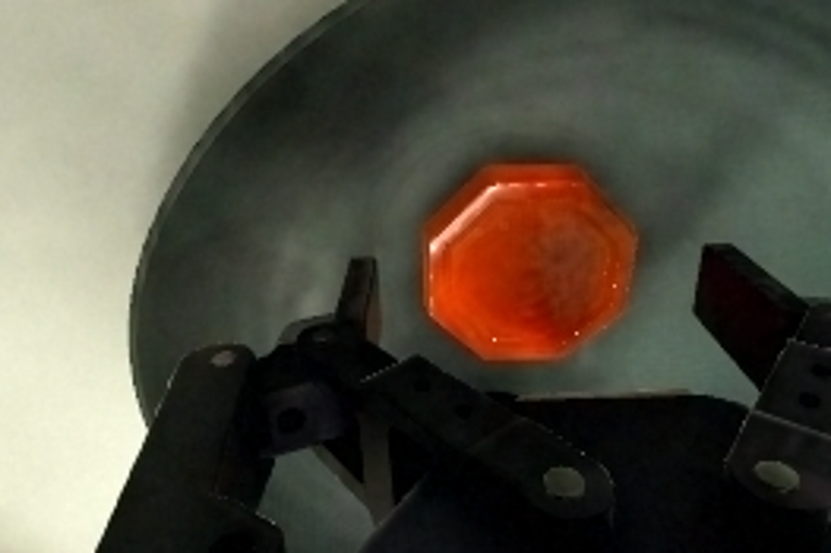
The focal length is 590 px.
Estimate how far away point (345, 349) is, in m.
0.110
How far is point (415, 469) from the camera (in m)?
0.100
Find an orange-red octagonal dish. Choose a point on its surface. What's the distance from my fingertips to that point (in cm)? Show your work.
Where the fingertips would meet: pixel (530, 262), depth ≈ 17.2 cm
Orange-red octagonal dish: pixel (541, 225), depth ≈ 16.0 cm
Ahead = object depth - fingertip depth = 16.0 - 17.2 = -1.2 cm
Right of the fingertips ≈ 0.2 cm
Down from the fingertips ≈ -1.0 cm
Total distance = √(ahead² + right² + down²) = √((-1.2)² + 0.2² + (-1.0)²) = 1.6 cm
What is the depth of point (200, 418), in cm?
9.4
